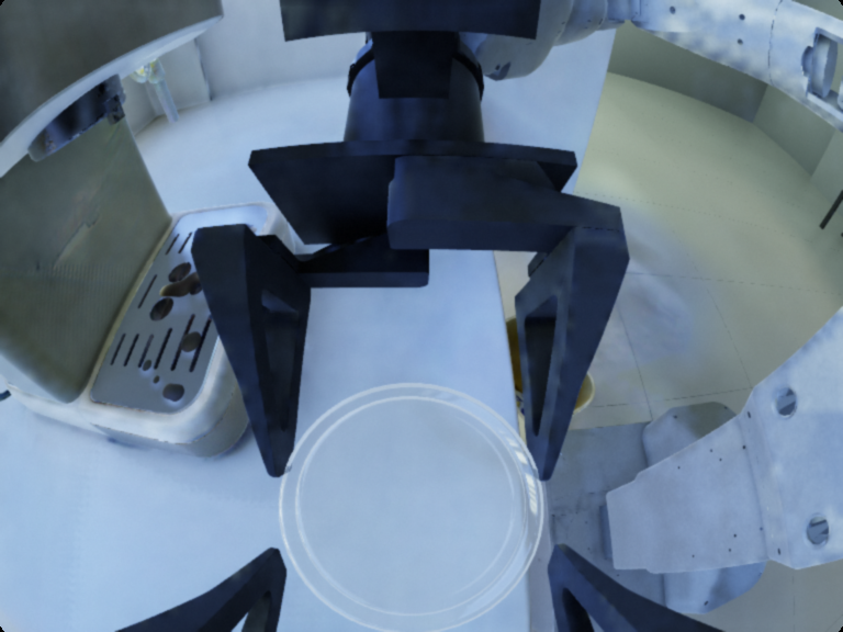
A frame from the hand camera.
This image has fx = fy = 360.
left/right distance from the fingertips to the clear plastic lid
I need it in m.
Left by 0.01 m.
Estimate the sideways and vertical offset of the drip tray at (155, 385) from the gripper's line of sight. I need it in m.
Left by 0.14 m, up by 0.03 m.
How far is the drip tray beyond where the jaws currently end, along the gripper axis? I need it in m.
Approx. 0.07 m.
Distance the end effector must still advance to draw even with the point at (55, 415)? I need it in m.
Approx. 0.06 m.
